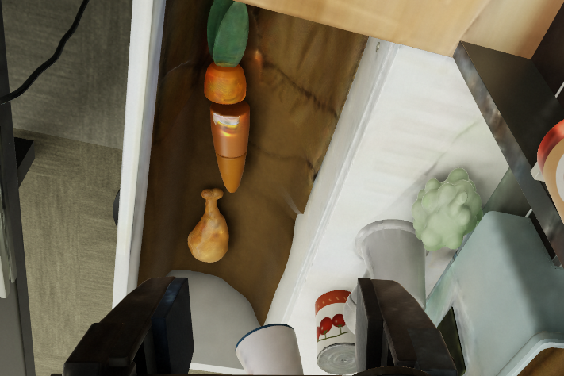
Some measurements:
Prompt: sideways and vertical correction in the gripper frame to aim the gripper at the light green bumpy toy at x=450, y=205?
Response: right: 10.7 centimetres, then down: 3.9 centimetres

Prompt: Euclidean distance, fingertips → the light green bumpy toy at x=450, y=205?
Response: 24.3 centimetres

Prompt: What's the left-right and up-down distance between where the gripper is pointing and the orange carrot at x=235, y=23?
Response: left: 4.3 centimetres, then up: 7.2 centimetres

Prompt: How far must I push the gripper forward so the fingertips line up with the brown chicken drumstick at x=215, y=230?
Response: 40.5 centimetres

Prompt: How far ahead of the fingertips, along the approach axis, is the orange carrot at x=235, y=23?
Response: 31.6 centimetres

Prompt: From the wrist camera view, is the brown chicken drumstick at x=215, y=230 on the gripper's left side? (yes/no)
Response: yes

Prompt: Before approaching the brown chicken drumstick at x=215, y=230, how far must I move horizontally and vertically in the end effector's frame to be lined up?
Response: left: 8.3 centimetres, then down: 13.0 centimetres

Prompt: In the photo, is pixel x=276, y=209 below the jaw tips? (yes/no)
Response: no

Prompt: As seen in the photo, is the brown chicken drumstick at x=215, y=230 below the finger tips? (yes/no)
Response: no

